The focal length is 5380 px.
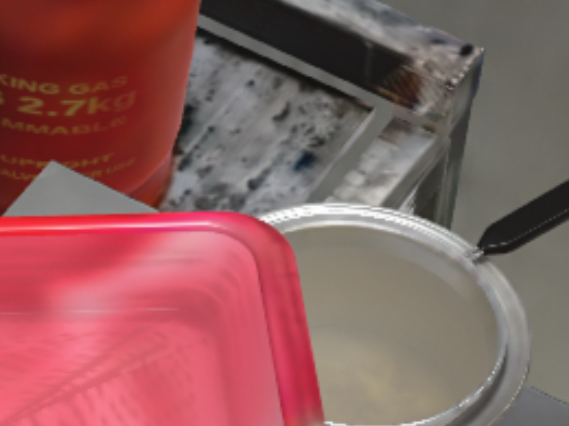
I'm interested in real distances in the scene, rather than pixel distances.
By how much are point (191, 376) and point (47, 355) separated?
86 millimetres

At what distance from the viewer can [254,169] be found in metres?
4.127

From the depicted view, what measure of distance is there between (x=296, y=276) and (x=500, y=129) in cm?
132.4

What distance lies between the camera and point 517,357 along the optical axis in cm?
342.3

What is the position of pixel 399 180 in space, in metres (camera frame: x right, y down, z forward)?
(0.088, -0.025, 4.119)

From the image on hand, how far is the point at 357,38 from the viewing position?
4139 mm

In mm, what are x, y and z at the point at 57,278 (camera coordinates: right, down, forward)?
(-134, 39, 3177)

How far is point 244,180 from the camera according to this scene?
411.8cm

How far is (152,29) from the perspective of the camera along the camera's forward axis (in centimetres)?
392.1

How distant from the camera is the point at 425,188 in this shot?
4152 mm

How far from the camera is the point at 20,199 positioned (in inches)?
142.26

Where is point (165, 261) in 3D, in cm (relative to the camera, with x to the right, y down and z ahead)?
(-7.0, 2.8, 317.9)

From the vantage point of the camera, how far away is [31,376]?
315.4 centimetres

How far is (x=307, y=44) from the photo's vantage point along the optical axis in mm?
4168
